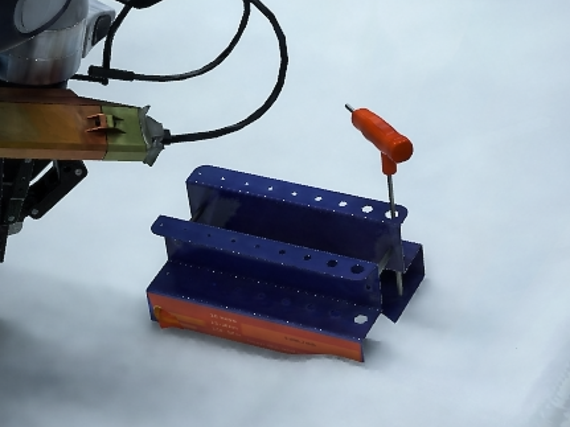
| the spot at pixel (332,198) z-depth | 163 cm |
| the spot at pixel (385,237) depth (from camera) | 161 cm |
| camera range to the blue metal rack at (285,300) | 166 cm |
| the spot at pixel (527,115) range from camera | 183 cm |
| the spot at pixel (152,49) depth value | 198 cm |
